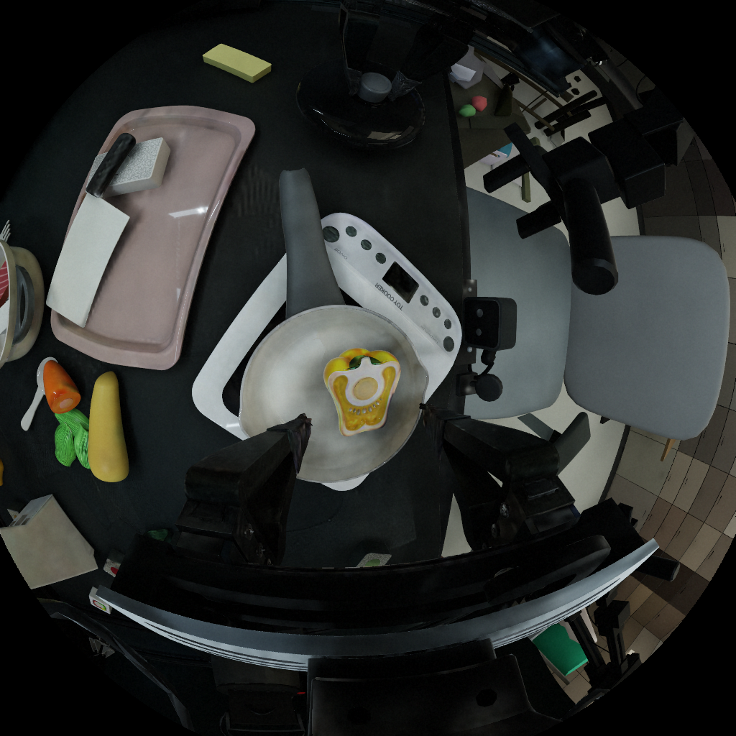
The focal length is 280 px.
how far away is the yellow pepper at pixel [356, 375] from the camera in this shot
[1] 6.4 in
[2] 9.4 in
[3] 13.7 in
[1] 6.4 in
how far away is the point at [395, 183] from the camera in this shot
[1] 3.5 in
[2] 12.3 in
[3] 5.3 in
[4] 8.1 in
[4] 8.1 in
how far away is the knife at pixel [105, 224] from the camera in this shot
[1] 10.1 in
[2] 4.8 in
[2] 4.8 in
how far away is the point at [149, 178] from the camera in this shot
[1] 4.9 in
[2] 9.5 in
[1] 4.9 in
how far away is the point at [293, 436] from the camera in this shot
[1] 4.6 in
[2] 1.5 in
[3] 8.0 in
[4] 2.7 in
[1] 4.6 in
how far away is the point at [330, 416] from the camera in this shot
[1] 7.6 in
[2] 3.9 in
[1] 7.6 in
